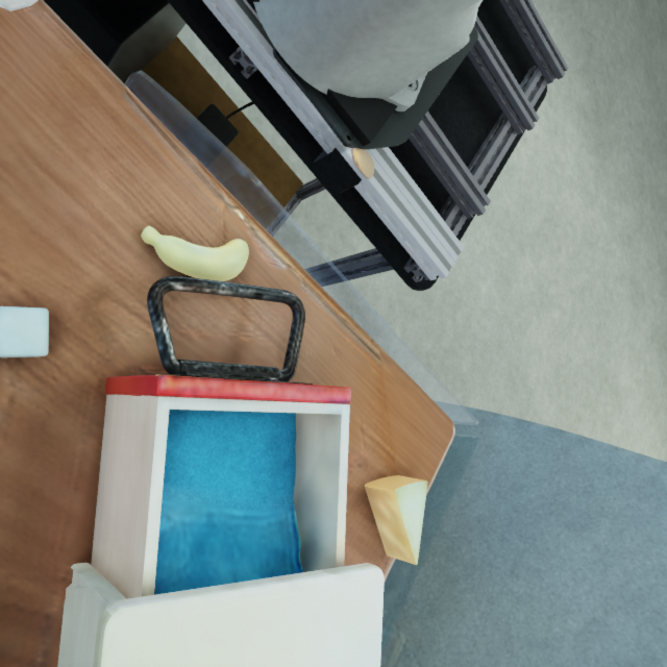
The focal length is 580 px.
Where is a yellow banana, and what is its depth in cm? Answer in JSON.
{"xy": [223, 260], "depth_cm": 35.8}
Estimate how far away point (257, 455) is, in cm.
34.0
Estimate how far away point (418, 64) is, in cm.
40.4
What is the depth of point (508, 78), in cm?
57.7
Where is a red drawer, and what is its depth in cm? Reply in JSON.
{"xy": [195, 381], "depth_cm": 27.5}
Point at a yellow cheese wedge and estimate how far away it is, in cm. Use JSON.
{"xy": [405, 493], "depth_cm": 41.7}
